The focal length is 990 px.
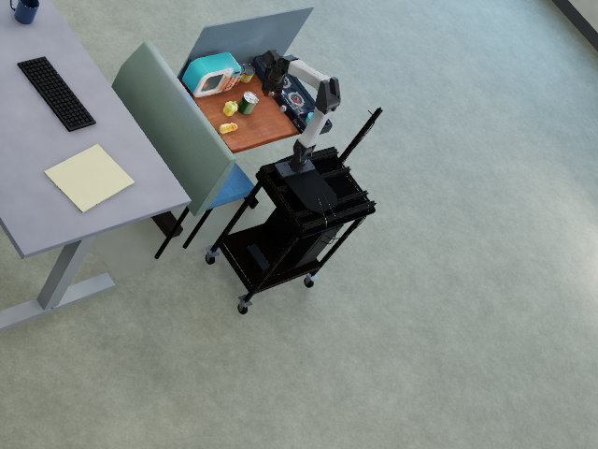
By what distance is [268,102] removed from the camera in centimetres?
447.5

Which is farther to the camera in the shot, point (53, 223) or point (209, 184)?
point (209, 184)

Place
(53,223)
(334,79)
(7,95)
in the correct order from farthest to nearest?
(334,79) > (7,95) > (53,223)

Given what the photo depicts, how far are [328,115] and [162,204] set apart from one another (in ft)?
2.62

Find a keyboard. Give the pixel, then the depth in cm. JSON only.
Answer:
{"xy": [77, 117], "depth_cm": 380.1}

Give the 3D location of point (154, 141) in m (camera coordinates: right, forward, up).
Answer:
(-0.624, 4.267, 0.358)

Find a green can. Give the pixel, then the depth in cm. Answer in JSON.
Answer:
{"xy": [251, 97], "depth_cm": 431.7}

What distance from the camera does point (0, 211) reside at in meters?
3.40

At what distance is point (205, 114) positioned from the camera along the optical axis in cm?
422.8

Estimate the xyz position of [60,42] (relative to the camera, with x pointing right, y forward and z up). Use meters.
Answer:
(-0.975, 4.030, 0.742)

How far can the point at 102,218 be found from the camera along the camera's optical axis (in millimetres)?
3594

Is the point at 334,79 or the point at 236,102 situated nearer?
the point at 334,79

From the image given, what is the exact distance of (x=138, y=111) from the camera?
4.29 metres

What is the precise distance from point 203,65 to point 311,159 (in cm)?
64.0

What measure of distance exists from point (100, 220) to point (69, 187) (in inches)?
6.54

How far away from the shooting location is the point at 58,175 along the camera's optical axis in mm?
3606

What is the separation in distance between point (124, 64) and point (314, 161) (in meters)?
0.93

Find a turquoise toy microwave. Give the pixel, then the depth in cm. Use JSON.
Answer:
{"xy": [225, 69], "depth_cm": 422.3}

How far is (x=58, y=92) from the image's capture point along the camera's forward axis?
383.8 centimetres

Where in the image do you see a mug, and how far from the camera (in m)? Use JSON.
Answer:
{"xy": [28, 7], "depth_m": 3.924}

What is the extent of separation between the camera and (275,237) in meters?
4.67
